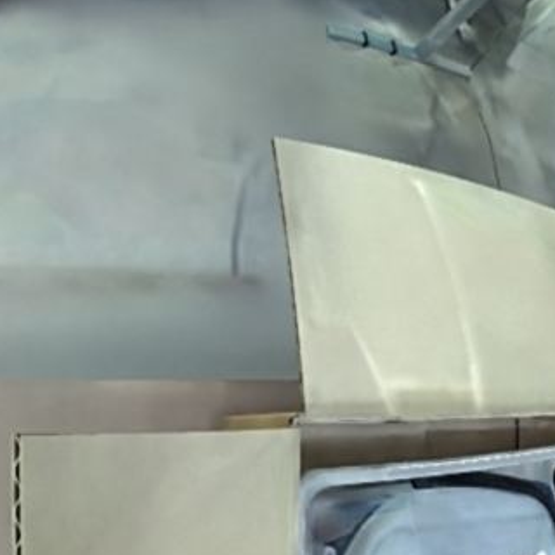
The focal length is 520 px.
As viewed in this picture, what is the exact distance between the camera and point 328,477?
0.198m

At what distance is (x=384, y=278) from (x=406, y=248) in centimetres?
2.2

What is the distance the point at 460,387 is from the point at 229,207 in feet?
3.768

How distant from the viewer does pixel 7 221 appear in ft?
3.598

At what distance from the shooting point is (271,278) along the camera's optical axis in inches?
51.36

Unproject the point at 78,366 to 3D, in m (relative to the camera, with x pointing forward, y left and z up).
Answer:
(1.070, 0.438, -0.192)

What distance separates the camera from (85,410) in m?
0.240

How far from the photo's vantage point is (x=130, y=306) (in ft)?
3.781

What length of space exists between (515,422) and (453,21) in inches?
61.98

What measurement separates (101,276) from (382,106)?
3.461 ft

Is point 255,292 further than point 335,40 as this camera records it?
No

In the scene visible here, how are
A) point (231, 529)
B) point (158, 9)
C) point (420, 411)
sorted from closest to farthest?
point (231, 529) → point (420, 411) → point (158, 9)

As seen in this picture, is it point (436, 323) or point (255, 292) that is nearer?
point (436, 323)

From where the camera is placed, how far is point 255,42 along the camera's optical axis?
4.970 feet

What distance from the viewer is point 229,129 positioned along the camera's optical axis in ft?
4.541

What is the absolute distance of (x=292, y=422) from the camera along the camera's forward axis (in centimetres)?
18.3

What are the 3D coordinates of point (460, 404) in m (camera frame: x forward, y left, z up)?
(0.203, -0.078, -0.050)

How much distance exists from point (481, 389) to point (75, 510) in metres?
0.184

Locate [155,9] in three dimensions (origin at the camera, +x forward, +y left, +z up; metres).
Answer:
(1.423, 0.334, 0.836)

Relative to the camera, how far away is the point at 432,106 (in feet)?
5.670

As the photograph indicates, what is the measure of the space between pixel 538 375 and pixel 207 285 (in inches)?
41.32

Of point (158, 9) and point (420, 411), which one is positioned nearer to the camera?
point (420, 411)

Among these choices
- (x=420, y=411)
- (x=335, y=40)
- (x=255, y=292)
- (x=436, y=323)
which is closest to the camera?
(x=420, y=411)
